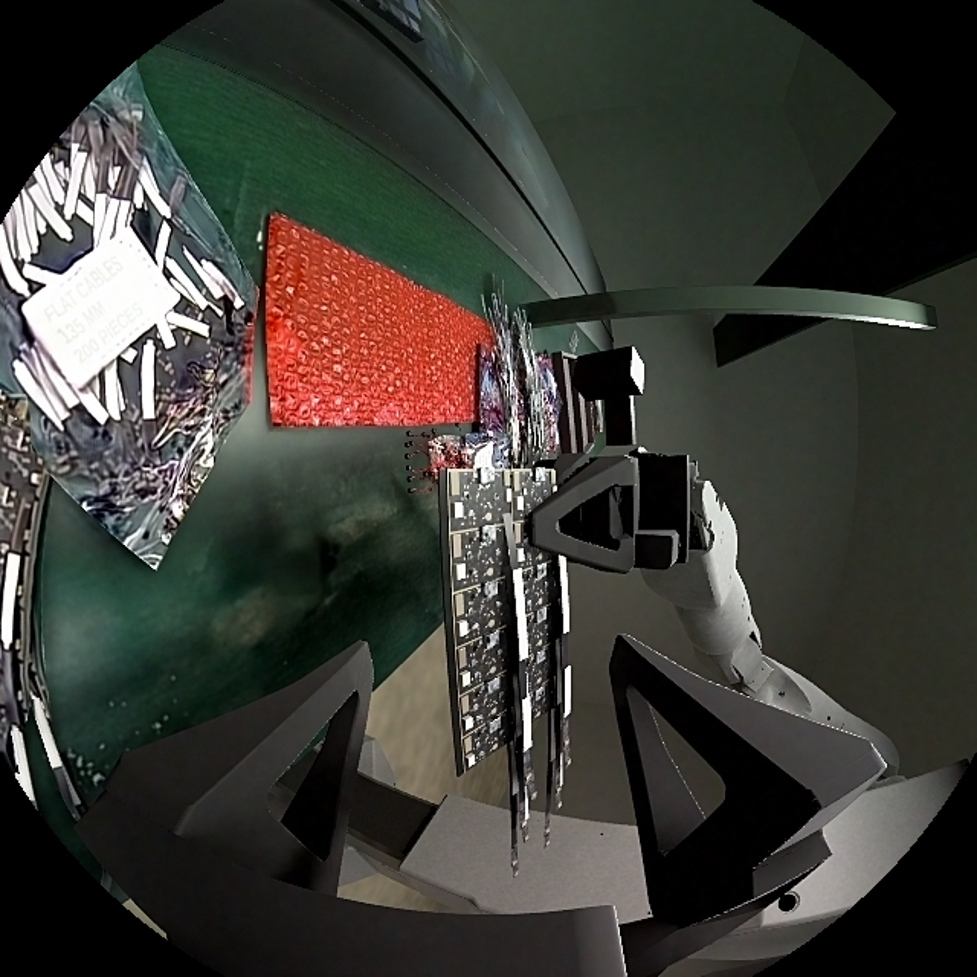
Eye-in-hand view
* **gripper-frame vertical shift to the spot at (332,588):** 6.5 cm down
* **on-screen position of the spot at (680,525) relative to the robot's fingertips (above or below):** Above
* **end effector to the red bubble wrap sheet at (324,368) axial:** 16.4 cm
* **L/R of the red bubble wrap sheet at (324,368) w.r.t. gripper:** Left
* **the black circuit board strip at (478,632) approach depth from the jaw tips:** 3.9 cm
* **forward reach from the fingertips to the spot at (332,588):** 12.7 cm
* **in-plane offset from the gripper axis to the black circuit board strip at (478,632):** 0.5 cm to the left, 2.3 cm down
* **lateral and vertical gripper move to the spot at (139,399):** 15.4 cm to the left, 7.9 cm up
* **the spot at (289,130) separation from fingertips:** 35.1 cm
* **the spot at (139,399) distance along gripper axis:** 4.1 cm
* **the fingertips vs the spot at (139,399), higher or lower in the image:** Lower
